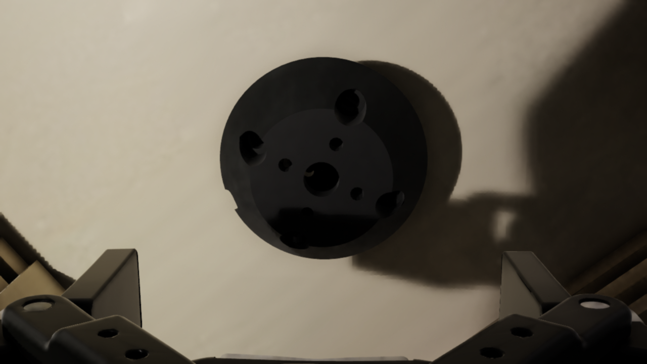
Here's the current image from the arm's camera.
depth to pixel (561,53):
30cm
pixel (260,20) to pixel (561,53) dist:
12cm
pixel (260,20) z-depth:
30cm
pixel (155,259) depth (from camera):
33cm
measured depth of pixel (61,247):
33cm
